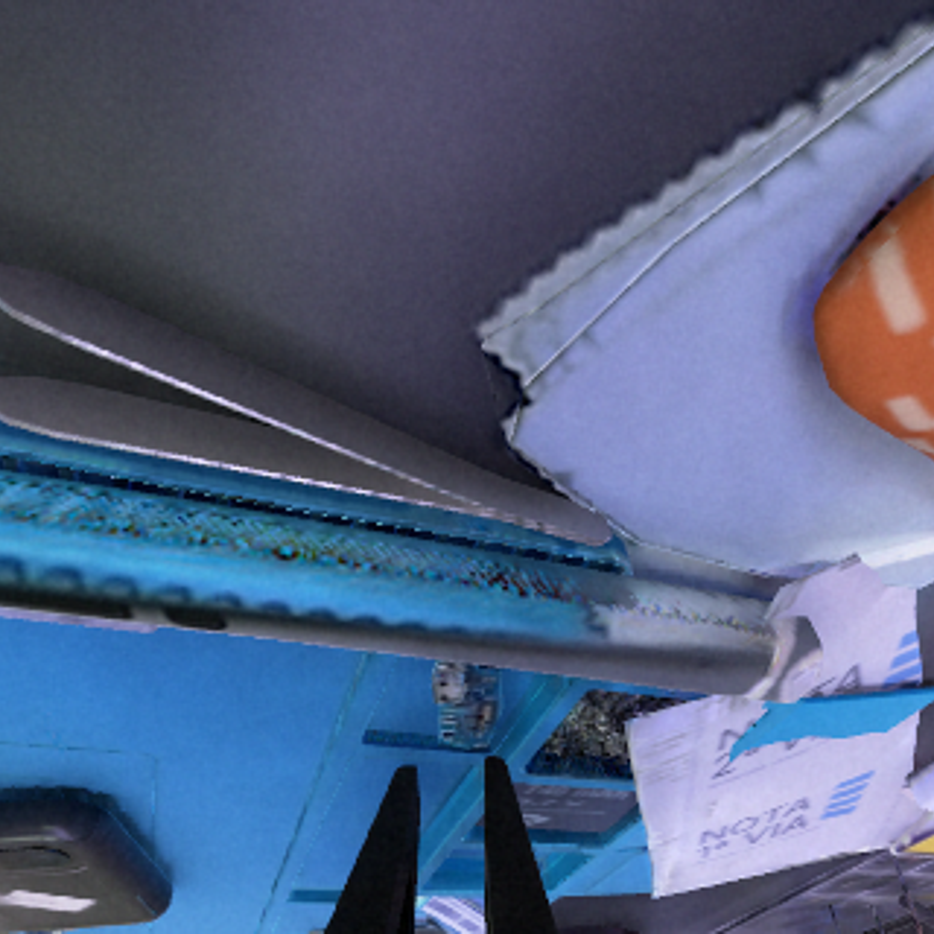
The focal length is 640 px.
The distance separating the white receipts seen at (739,812) from the fingertips is 10 cm.
Relative to the gripper, point (106,71) is on the left.
The separation between the fingertips and point (474,337) measures 8 cm.
The left/right gap between the gripper fingers and point (523,194) measures 1 cm right.
